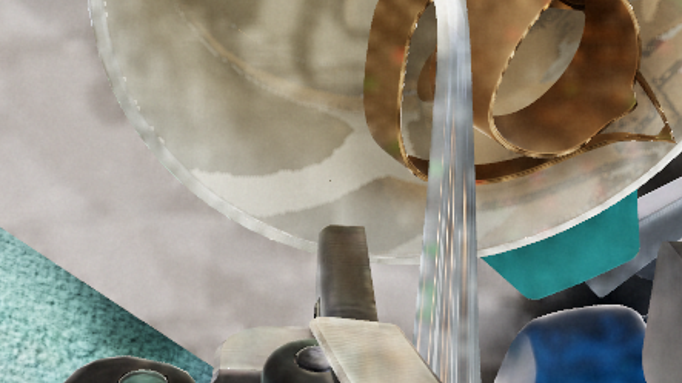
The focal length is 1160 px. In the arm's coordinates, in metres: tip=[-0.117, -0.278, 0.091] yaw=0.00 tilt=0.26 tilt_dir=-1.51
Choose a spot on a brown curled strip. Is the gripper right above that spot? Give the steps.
Brown curled strip: pixel (545, 126)
Spot straight below the gripper: (468, 146)
Gap right in the image ≈ 0.023 m
Gap up in the image ≈ -0.019 m
Image right, in the arm's axes = (cos(yaw), sin(yaw)) = (cos(0.00), sin(0.00)) = (1.000, 0.000)
Image up, in the arm's axes = (-sin(yaw), cos(yaw)) = (0.000, 1.000)
Move = gap right × image right + gap up × image up = 0.023 × (1.000, 0.000) + (-0.019) × (0.000, 1.000) = (0.023, -0.019) m
Goal = tip + move = (-0.117, -0.278) + (0.023, -0.019) = (-0.094, -0.297) m
Length of the move = √(0.023² + (-0.019)²) = 0.030 m
Lined up (within 0.02 m)? 0.030 ≥ 0.02, so no
